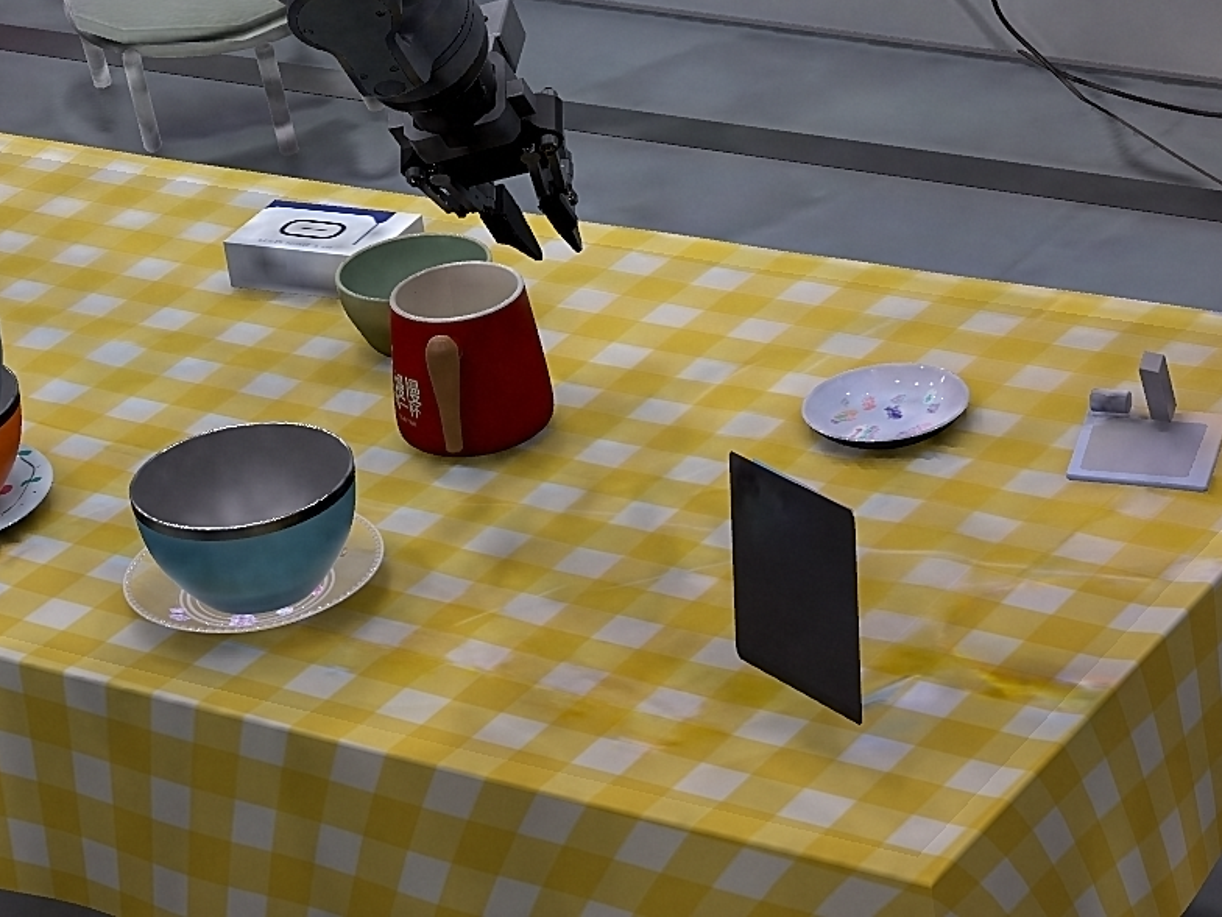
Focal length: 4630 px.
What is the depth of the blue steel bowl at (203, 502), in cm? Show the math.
Real size ≈ 11.6 cm
Edge pixels: (135, 517), (353, 517)
Size in the image = 353 - 135 = 218 px
Depth = focal length * real size / size in the image = 4630 * 11.6 / 218 = 246.4 cm
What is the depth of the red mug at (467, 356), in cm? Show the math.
Real size ≈ 11.7 cm
Edge pixels: (454, 262), (481, 455)
Size in the image = sqrt((481 - 454)^2 + (455 - 262)^2) = 195 px
Depth = focal length * real size / size in the image = 4630 * 11.7 / 195 = 277.8 cm
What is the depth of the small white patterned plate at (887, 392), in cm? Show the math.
Real size ≈ 9.4 cm
Edge pixels: (801, 406), (967, 406)
Size in the image = 967 - 801 = 166 px
Depth = focal length * real size / size in the image = 4630 * 9.4 / 166 = 262.2 cm
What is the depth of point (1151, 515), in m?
2.445
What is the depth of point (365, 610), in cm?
248.4
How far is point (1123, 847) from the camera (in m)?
2.320
